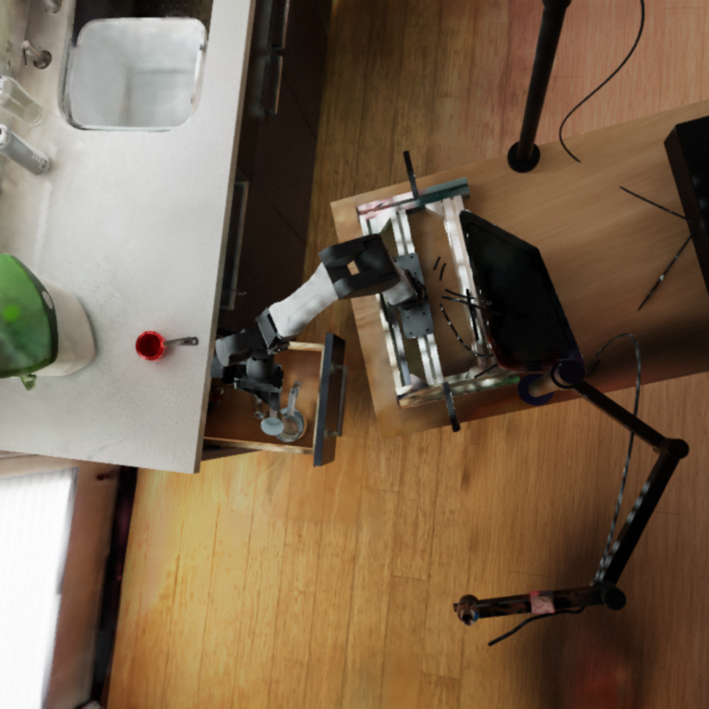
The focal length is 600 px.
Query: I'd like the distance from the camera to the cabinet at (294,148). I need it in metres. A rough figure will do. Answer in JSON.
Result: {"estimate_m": 2.0}
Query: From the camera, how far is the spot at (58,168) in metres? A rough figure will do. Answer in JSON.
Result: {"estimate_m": 1.6}
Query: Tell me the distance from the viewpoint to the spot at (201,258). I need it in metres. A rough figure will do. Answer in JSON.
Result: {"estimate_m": 1.5}
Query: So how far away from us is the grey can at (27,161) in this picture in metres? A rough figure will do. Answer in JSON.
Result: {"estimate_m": 1.5}
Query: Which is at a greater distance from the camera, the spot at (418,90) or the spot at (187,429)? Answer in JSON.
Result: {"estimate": "spot at (418,90)"}
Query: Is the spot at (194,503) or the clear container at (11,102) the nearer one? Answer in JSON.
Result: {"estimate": "clear container at (11,102)"}
